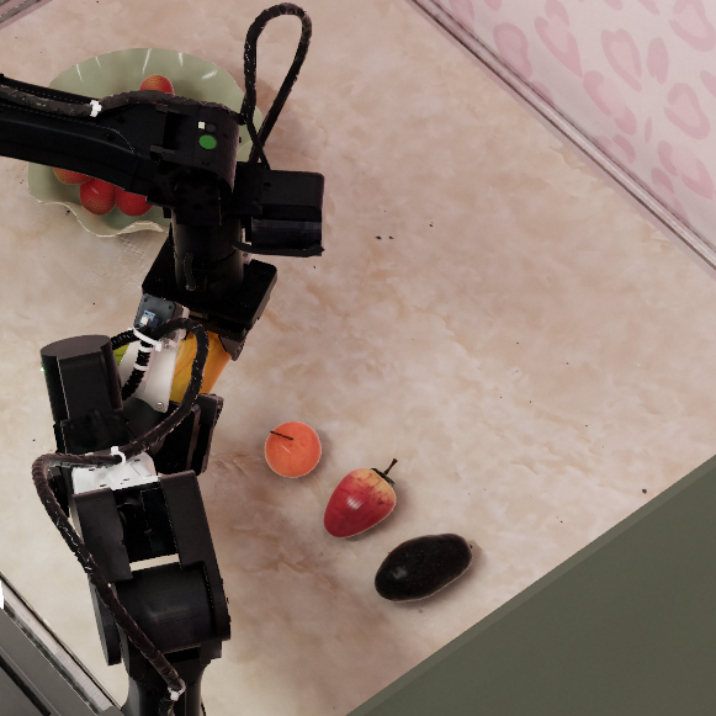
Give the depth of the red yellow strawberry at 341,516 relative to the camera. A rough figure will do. Looking through the camera, the red yellow strawberry at 341,516 is about 2.8 m away.
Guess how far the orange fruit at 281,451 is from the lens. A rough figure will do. By my estimate, the orange fruit at 281,451 is 2.8 m from the camera.
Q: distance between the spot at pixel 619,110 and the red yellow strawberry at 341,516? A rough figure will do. From the spot at pixel 619,110 to the red yellow strawberry at 341,516 it is 0.5 m.
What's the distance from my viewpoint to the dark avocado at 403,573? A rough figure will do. Along the camera's viewing axis, the dark avocado at 403,573 is 2.8 m out.
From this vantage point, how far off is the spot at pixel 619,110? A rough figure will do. Along the camera's viewing axis, the spot at pixel 619,110 is 3.1 m out.
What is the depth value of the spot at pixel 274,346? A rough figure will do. The photo places the spot at pixel 274,346 at a depth of 3.0 m.
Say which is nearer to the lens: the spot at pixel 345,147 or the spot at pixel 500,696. The spot at pixel 345,147 and the spot at pixel 500,696 differ in depth, and the closer of them is the spot at pixel 500,696.
